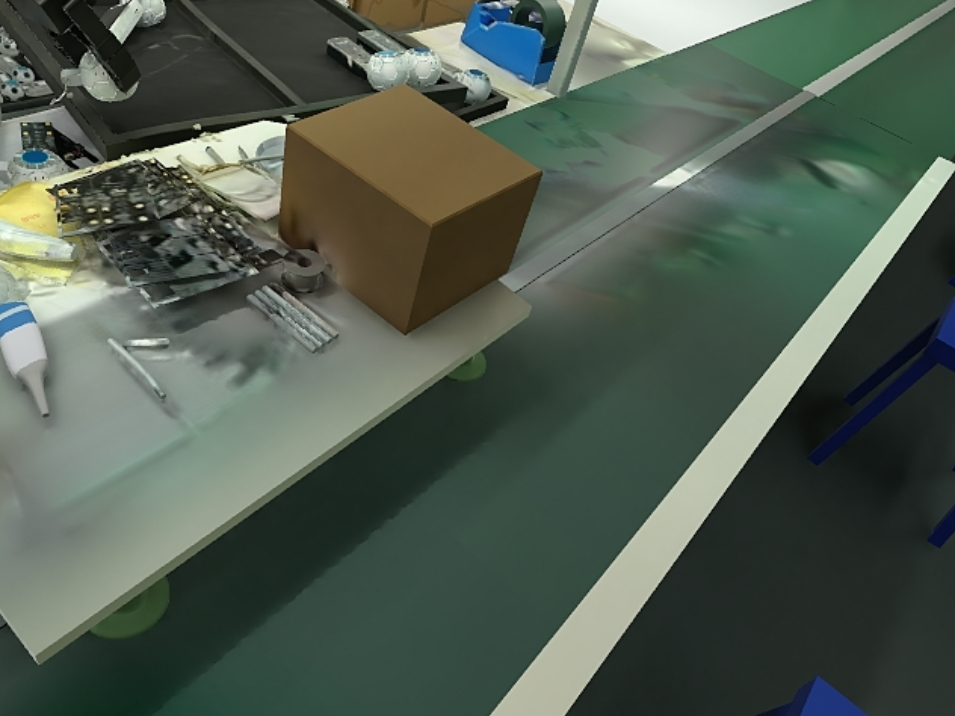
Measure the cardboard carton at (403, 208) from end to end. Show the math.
True size ≈ 28.3 cm
Opposite edges: (285, 133), (505, 273)
Apparent size = √((505 - 285)² + (273 - 133)²) = 261 px
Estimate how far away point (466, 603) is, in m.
0.66
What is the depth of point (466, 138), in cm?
78.6
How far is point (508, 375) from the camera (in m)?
0.88
